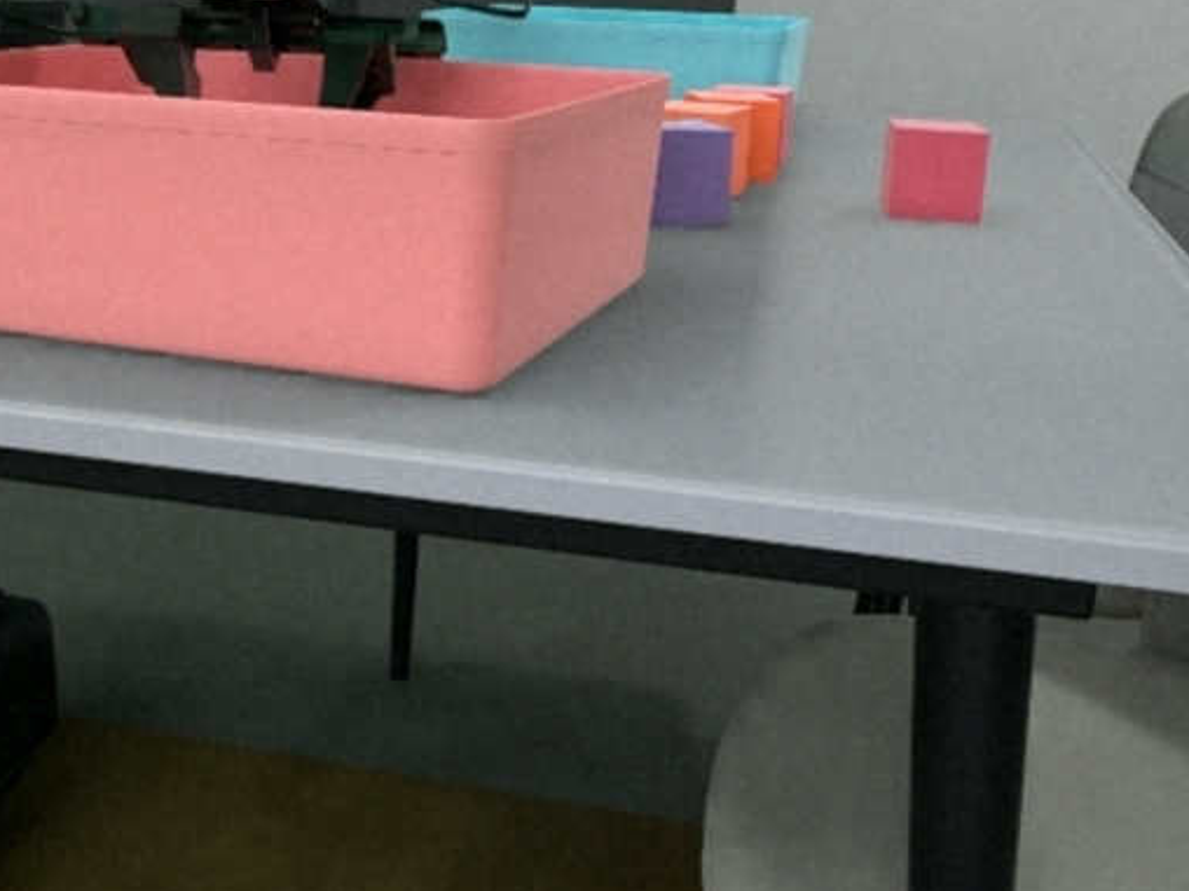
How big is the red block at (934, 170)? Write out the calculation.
Physical size: about 6.6 cm
Edge pixels: (882, 167), (985, 173)
Size in pixels = sqrt((985 - 882)^2 + (173 - 167)^2) = 103 px
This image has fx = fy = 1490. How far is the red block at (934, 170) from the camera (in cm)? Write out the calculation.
Distance from the camera = focal length * physical size / size in pixels = 1490 * 6.6 / 103 = 95.5 cm
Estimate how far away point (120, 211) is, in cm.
58.1
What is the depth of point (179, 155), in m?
0.56
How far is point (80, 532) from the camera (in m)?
2.37
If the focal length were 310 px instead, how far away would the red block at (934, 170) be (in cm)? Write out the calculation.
Distance from the camera = focal length * physical size / size in pixels = 310 * 6.6 / 103 = 19.9 cm
